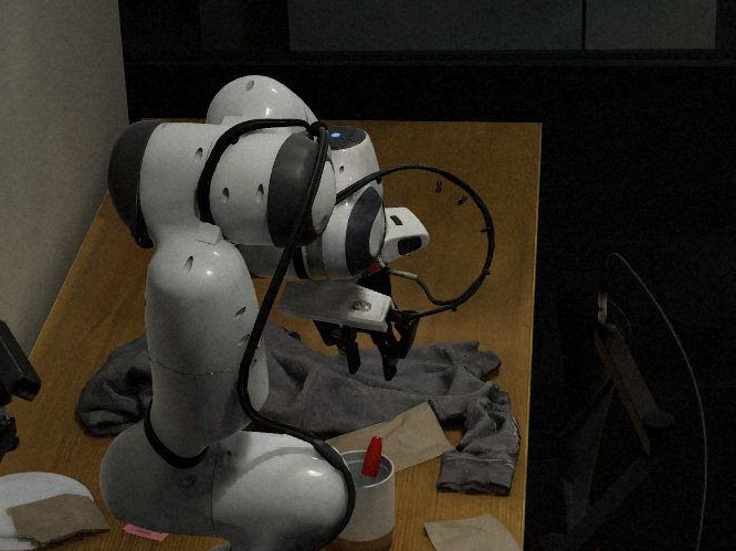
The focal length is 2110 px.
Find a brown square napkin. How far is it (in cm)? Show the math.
Pixel: (40, 523)
Opposite edges: (16, 529), (100, 509)
Apparent size = sqrt((100 - 16)**2 + (529 - 509)**2) = 86 px
Physical size ~ 11.7 cm
Distance from the camera = focal length * physical size / apparent size = 2110 * 11.7 / 86 = 287.1 cm
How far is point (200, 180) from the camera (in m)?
1.93
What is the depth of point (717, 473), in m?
4.29
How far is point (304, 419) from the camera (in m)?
2.95
